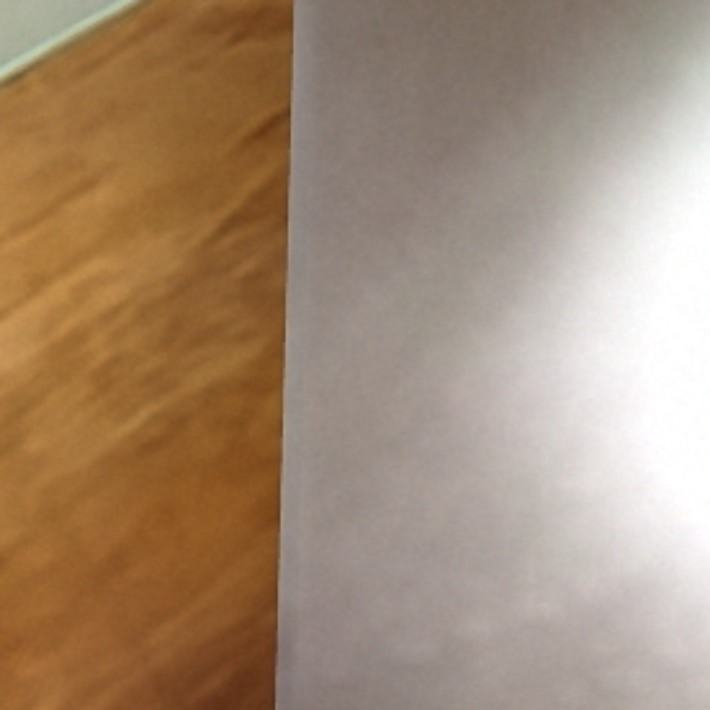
- deeper of the steel cleaver near column 670, row 595 and pixel column 21, row 515: Pixel column 21, row 515
- camera-to-pixel column 472, row 595 distance: 11.4cm
- closest between pixel column 613, row 459 and pixel column 482, row 171: Pixel column 613, row 459
- depth reading for pixel column 510, row 317: 13.2cm
- estimated depth of pixel column 600, row 276: 13.5cm
- pixel column 137, row 664 depth (from camera): 15.8cm
- measured distance pixel column 472, row 595 to the steel cleaver near column 670, row 595: 2.6cm
- Euclidean distance pixel column 510, row 317 to pixel column 613, row 459: 2.5cm
